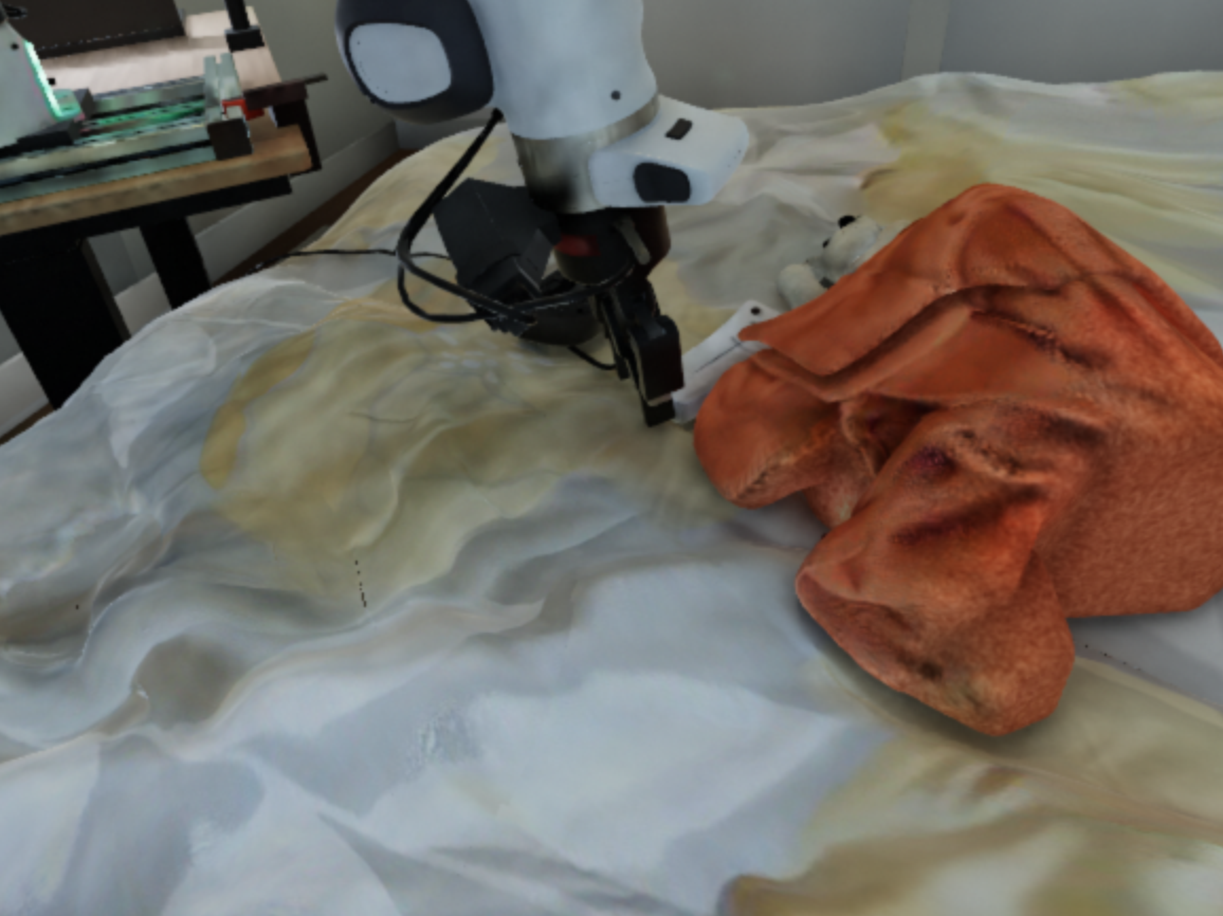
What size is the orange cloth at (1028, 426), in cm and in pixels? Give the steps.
Physical span ≈ 24.7 cm
Edges: (797, 594), (1190, 309)
Apparent span = √((1190 - 797)² + (594 - 309)²) = 485 px
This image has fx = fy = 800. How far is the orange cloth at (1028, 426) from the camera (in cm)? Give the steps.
Distance from the camera = focal length × physical span / apparent span = 800 × 24.7 / 485 = 40.7 cm
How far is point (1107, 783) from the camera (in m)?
0.35
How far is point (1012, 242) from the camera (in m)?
0.42
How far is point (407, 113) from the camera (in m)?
0.46
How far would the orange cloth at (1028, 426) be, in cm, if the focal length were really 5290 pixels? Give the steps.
Distance from the camera = focal length × physical span / apparent span = 5290 × 24.7 / 485 = 269.4 cm
